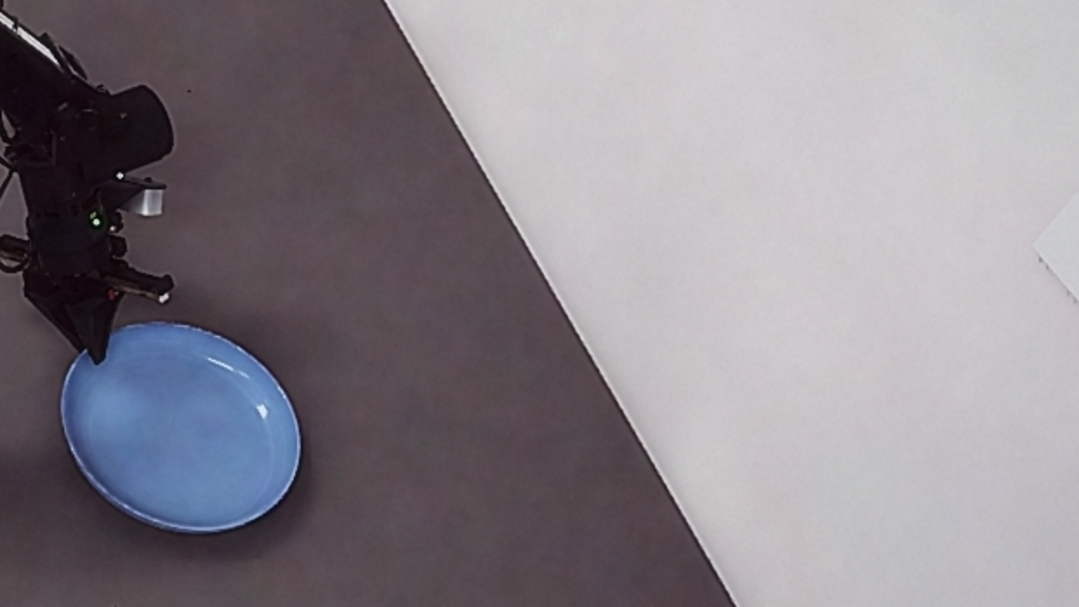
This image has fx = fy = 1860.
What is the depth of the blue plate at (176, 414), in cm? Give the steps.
Real size ≈ 19.7 cm
Opposite edges: (68, 372), (289, 483)
Apparent size = sqrt((289 - 68)^2 + (483 - 372)^2) = 247 px
Depth = focal length * real size / apparent size = 1860 * 19.7 / 247 = 148.3 cm
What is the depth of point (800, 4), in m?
1.43
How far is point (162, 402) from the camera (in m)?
1.51
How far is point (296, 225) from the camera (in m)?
1.71
